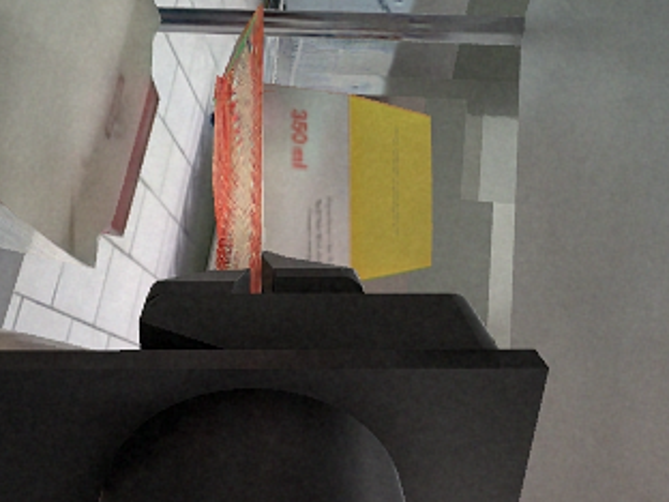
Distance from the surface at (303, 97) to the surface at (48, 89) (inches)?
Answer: Around 9.9 in, point to point.
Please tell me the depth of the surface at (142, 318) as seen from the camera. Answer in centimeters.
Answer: The camera is 11.5 cm from the surface at (142, 318).
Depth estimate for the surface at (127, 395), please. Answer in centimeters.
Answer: It's roughly 10.0 cm from the lens.
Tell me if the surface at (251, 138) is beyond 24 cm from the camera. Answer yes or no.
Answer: No
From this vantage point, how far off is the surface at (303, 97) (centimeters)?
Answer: I'd estimate 27.0 cm.
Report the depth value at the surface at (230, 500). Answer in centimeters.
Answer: 8.0 cm or so.
